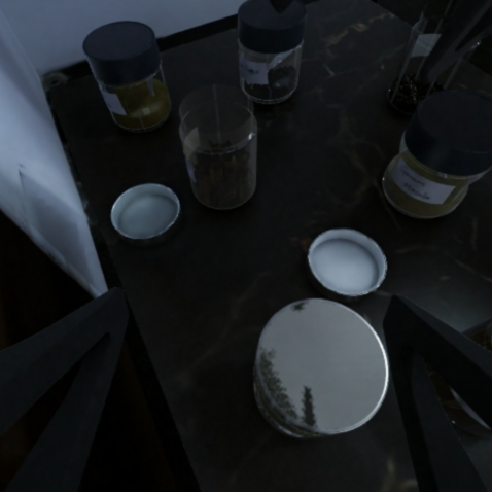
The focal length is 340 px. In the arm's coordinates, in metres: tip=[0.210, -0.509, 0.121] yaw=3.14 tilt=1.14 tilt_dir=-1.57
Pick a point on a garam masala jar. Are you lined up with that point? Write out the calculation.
Garam masala jar: at (445, 192)
Where the gripper would land if lowered straight down: (252, 389)
Offset right in the image ≈ 0.185 m
Offset up in the image ≈ 0.184 m
Image right, in the arm's axes = (cos(yaw), sin(yaw)) = (cos(3.14), sin(3.14)) = (-1.000, 0.002)
Image up, in the arm's axes = (-sin(yaw), cos(yaw)) = (-0.002, -1.000)
Move = offset right × image right + offset up × image up = 0.185 × (-1.000, 0.002) + 0.184 × (-0.002, -1.000) = (-0.185, -0.184) m
New position = tip + move = (0.210, -0.509) + (-0.185, -0.184) = (0.025, -0.693) m
Distance to move = √((-0.185)² + (-0.184)²) = 0.261 m
Lined up (within 0.02 m)? 0.261 ≥ 0.02, so no
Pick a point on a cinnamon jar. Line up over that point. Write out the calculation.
Cinnamon jar: at (221, 178)
Where the gripper would land if lowered straight down: (252, 389)
Offset right in the image ≈ -0.039 m
Offset up in the image ≈ 0.195 m
Image right, in the arm's axes = (cos(yaw), sin(yaw)) = (cos(3.14), sin(3.14)) = (-1.000, 0.002)
Image up, in the arm's axes = (-sin(yaw), cos(yaw)) = (-0.002, -1.000)
Move = offset right × image right + offset up × image up = -0.039 × (-1.000, 0.002) + 0.195 × (-0.002, -1.000) = (0.039, -0.195) m
New position = tip + move = (0.210, -0.509) + (0.039, -0.195) = (0.249, -0.704) m
Distance to move = √(0.039² + (-0.195)²) = 0.199 m
Lined up already (within 0.02 m)? 0.199 ≥ 0.02, so no
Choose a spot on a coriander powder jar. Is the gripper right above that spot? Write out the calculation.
Coriander powder jar: at (144, 102)
Where the gripper would land if lowered straight down: (252, 389)
Offset right in the image ≈ -0.152 m
Offset up in the image ≈ 0.332 m
Image right, in the arm's axes = (cos(yaw), sin(yaw)) = (cos(3.14), sin(3.14)) = (-1.000, 0.002)
Image up, in the arm's axes = (-sin(yaw), cos(yaw)) = (-0.002, -1.000)
Move = offset right × image right + offset up × image up = -0.152 × (-1.000, 0.002) + 0.332 × (-0.002, -1.000) = (0.151, -0.332) m
New position = tip + move = (0.210, -0.509) + (0.151, -0.332) = (0.361, -0.841) m
Distance to move = √(0.151² + (-0.332)²) = 0.365 m
Lined up (within 0.02 m)? 0.365 ≥ 0.02, so no
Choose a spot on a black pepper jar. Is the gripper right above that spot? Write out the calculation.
Black pepper jar: at (282, 74)
Where the gripper would land if lowered straight down: (252, 389)
Offset right in the image ≈ 0.026 m
Offset up in the image ≈ 0.393 m
Image right, in the arm's axes = (cos(yaw), sin(yaw)) = (cos(3.14), sin(3.14)) = (-1.000, 0.002)
Image up, in the arm's axes = (-sin(yaw), cos(yaw)) = (-0.002, -1.000)
Move = offset right × image right + offset up × image up = 0.026 × (-1.000, 0.002) + 0.393 × (-0.002, -1.000) = (-0.027, -0.393) m
New position = tip + move = (0.210, -0.509) + (-0.027, -0.393) = (0.183, -0.902) m
Distance to move = √((-0.027)² + (-0.393)²) = 0.394 m
Lined up (within 0.02 m)? 0.394 ≥ 0.02, so no
